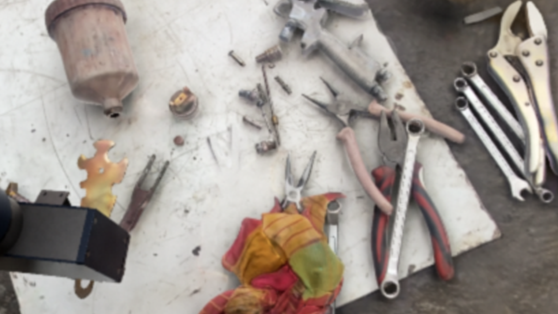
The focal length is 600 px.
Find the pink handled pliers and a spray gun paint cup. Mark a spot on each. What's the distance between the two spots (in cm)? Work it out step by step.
Pink handled pliers: pixel (348, 107), depth: about 68.9 cm
Spray gun paint cup: pixel (113, 67), depth: about 68.9 cm
Offset across the image: about 27.2 cm
Depth offset = 68.9 - 68.9 = 0.0 cm
Straight-line distance = sqrt(offset across the image^2 + depth offset^2) = sqrt(27.2^2 + 0.0^2) = 27.2 cm
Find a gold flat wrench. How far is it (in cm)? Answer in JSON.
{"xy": [100, 183], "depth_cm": 62.1}
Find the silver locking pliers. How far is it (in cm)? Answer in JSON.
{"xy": [545, 137], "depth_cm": 63.6}
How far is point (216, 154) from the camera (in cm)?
71.7
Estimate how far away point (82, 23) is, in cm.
69.5
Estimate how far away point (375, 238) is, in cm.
63.8
